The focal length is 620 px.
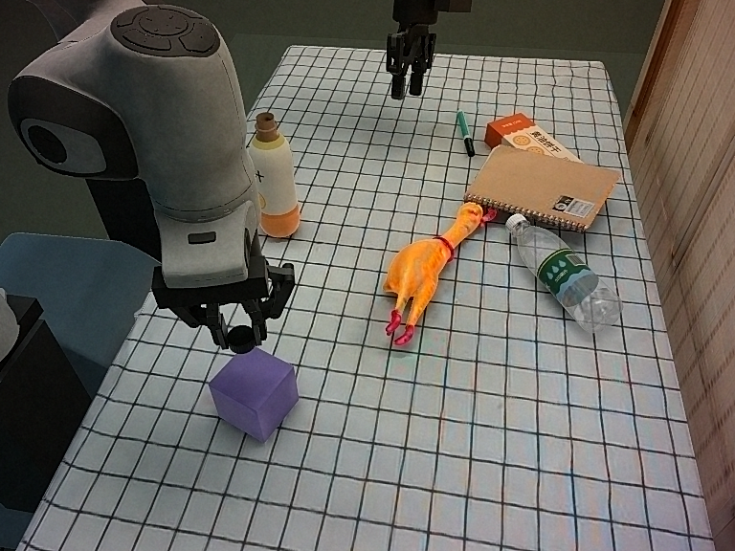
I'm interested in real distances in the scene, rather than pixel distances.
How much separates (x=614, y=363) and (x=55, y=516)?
693 mm

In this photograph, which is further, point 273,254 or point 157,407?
point 273,254

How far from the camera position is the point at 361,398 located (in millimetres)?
775

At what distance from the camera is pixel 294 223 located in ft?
3.168

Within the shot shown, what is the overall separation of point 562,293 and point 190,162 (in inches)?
22.34

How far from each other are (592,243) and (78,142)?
0.771 meters

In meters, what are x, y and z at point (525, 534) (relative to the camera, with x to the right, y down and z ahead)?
(0.168, 0.274, 0.655)

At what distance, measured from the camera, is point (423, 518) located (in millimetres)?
668

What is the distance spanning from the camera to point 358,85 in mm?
1325

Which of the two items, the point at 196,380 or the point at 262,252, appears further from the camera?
the point at 262,252

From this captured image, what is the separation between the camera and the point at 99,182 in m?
1.164

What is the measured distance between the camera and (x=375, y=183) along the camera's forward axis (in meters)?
1.084

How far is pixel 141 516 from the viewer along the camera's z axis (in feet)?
2.206

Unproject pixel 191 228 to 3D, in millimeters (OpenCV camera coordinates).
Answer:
(-139, -37, 489)

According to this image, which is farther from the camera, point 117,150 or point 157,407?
point 157,407

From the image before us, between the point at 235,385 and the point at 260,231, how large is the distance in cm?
35.3

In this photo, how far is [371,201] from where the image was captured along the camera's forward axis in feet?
3.442

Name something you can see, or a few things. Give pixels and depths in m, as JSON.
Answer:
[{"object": "brown spiral notebook", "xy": [522, 173], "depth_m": 1.017}, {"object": "purple cube", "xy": [256, 400], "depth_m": 0.691}, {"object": "clear water bottle", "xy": [553, 274], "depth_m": 0.857}, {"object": "rubber chicken", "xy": [410, 275], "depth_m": 0.846}]
